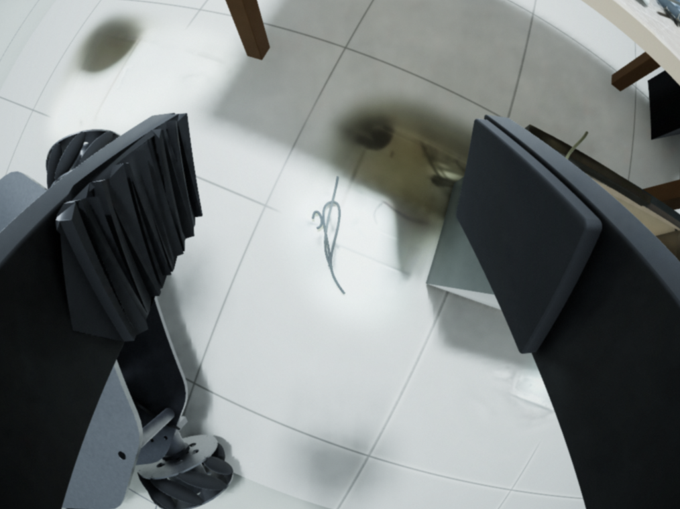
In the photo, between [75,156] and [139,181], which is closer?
[139,181]

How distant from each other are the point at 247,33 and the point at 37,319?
72.6 centimetres

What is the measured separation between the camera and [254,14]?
1.773 ft

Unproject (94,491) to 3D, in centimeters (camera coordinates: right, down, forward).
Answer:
(-35.4, 34.4, 33.4)

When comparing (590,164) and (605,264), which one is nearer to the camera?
(605,264)

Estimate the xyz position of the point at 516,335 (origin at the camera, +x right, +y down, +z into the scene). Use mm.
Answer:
(31, 14, 55)

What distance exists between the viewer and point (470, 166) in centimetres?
7.7

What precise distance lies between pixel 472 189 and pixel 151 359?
0.573 meters

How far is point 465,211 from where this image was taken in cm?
8.1

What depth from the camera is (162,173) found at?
0.063m

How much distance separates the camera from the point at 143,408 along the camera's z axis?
486 millimetres

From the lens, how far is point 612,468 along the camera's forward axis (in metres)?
0.028

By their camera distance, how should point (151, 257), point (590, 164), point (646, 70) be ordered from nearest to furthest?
1. point (151, 257)
2. point (590, 164)
3. point (646, 70)

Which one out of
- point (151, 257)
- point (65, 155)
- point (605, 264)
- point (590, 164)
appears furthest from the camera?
point (65, 155)

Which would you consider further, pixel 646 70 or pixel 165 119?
pixel 646 70

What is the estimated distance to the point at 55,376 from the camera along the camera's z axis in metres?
0.035

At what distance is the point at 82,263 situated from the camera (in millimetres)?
40

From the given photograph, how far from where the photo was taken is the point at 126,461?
13.31 inches

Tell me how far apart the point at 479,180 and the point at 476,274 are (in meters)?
0.400

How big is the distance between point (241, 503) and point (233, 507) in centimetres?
2.7

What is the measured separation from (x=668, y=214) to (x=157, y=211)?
0.632m

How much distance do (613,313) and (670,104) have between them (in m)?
1.172

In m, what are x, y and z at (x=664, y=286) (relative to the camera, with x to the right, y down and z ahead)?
(0.035, 0.003, 0.026)
